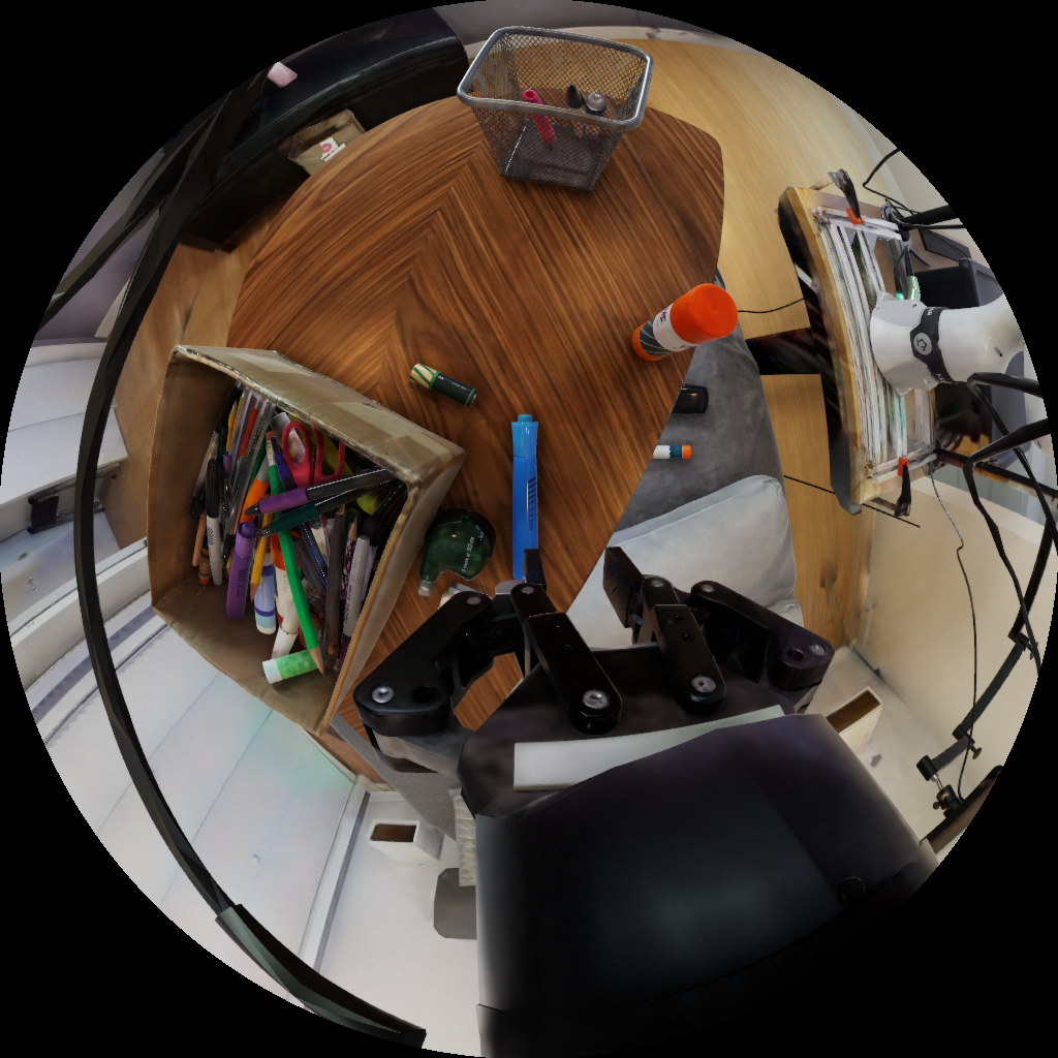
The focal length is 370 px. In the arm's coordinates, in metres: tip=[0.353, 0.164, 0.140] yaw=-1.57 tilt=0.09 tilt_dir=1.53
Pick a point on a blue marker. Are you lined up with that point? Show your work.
Blue marker: at (526, 507)
Going straight down, the gripper lands at: (558, 507)
Gap right in the picture ≈ -0.023 m
Gap up in the picture ≈ 0.004 m
Picture right, in the arm's axes = (cos(yaw), sin(yaw)) = (cos(-1.57), sin(-1.57)) = (0.001, -1.000)
Picture up, in the arm's axes = (-sin(yaw), cos(yaw)) = (1.000, 0.001)
Move = gap right × picture right + gap up × picture up = -0.023 × (0.001, -1.000) + 0.004 × (1.000, 0.001) = (0.004, 0.023) m
Target = tip + move = (0.353, 0.164) + (0.004, 0.023) = (0.357, 0.187) m
Distance to move = √(0.004² + 0.023²) = 0.023 m
Lined up (within 0.02 m)? 0.023 ≥ 0.02, so no
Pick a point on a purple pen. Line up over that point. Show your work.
Purple pen: at (289, 502)
Going straight down, the gripper lands at: (558, 507)
Gap right in the picture ≈ -0.175 m
Gap up in the picture ≈ 0.022 m
Picture right, in the arm's axes = (cos(yaw), sin(yaw)) = (cos(-1.57), sin(-1.57)) = (0.001, -1.000)
Picture up, in the arm's axes = (-sin(yaw), cos(yaw)) = (1.000, 0.001)
Move = gap right × picture right + gap up × picture up = -0.175 × (0.001, -1.000) + 0.022 × (1.000, 0.001) = (0.022, 0.175) m
Target = tip + move = (0.353, 0.164) + (0.022, 0.175) = (0.375, 0.339) m
Distance to move = √(0.022² + 0.175²) = 0.176 m
Lined up before moving (within 0.02 m)? 0.176 ≥ 0.02, so no
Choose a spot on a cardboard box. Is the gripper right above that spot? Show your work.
Cardboard box: at (207, 369)
Going straight down, the gripper lands at: (558, 507)
Gap right in the picture ≈ -0.244 m
Gap up in the picture ≈ 0.121 m
Picture right, in the arm's axes = (cos(yaw), sin(yaw)) = (cos(-1.57), sin(-1.57)) = (0.001, -1.000)
Picture up, in the arm's axes = (-sin(yaw), cos(yaw)) = (1.000, 0.001)
Move = gap right × picture right + gap up × picture up = -0.244 × (0.001, -1.000) + 0.121 × (1.000, 0.001) = (0.121, 0.244) m
Target = tip + move = (0.353, 0.164) + (0.121, 0.244) = (0.474, 0.408) m
Distance to move = √(0.121² + 0.244²) = 0.272 m
Lined up (within 0.02 m)? 0.272 ≥ 0.02, so no
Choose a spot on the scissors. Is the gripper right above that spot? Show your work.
Scissors: at (306, 471)
Going straight down, the gripper lands at: (558, 507)
Gap right in the picture ≈ -0.168 m
Gap up in the picture ≈ 0.039 m
Picture right, in the arm's axes = (cos(yaw), sin(yaw)) = (cos(-1.57), sin(-1.57)) = (0.001, -1.000)
Picture up, in the arm's axes = (-sin(yaw), cos(yaw)) = (1.000, 0.001)
Move = gap right × picture right + gap up × picture up = -0.168 × (0.001, -1.000) + 0.039 × (1.000, 0.001) = (0.039, 0.168) m
Target = tip + move = (0.353, 0.164) + (0.039, 0.168) = (0.392, 0.332) m
Distance to move = √(0.039² + 0.168²) = 0.172 m
Lined up (within 0.02 m)? 0.172 ≥ 0.02, so no
